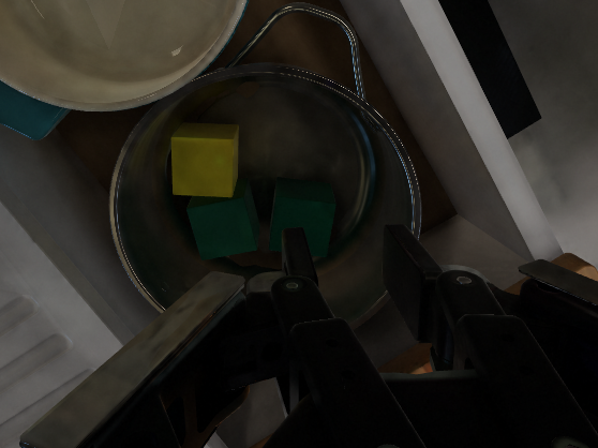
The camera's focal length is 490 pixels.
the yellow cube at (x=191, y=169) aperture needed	3.3 cm
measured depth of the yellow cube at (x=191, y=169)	23.4 cm
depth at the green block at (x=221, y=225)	24.2 cm
